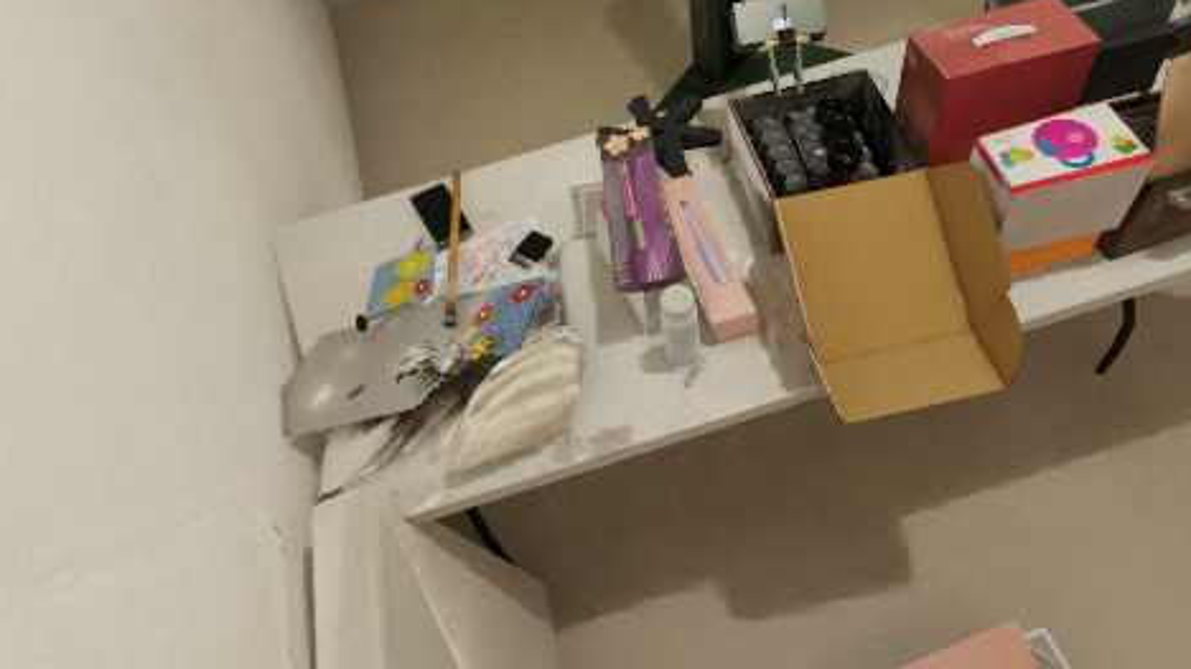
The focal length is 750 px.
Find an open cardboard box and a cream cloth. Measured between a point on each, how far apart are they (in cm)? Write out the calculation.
Open cardboard box: pixel (889, 331), depth ~ 119.1 cm
Cream cloth: pixel (494, 420), depth ~ 112.1 cm
Difference across the image ~ 62.4 cm
Depth difference = 119.1 - 112.1 = 7.0 cm
Distance = sqrt(difference across the image**2 + depth difference**2) = sqrt(62.4**2 + 7.0**2) = 62.8 cm
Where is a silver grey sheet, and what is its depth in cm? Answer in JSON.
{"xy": [306, 403], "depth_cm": 125.6}
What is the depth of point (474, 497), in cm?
114.7
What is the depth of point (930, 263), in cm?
121.1
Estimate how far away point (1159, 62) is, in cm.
139.6
